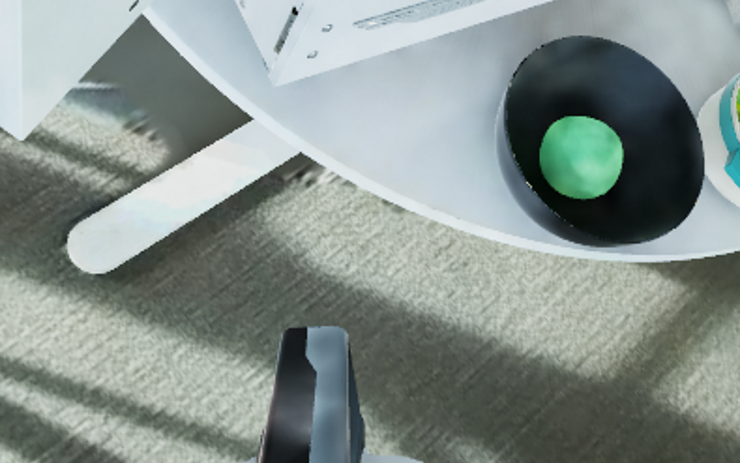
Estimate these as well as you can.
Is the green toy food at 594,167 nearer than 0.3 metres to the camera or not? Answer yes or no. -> no
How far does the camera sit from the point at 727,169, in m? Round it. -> approx. 0.77 metres
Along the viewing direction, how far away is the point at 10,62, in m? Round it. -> approx. 0.24 metres
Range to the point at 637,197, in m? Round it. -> approx. 0.78 metres
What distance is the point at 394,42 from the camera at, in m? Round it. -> approx. 0.68 metres
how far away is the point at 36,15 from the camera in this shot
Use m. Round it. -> approx. 0.22 metres
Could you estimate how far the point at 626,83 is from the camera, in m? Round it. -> approx. 0.79 metres
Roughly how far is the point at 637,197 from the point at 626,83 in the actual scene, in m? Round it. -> approx. 0.09 metres
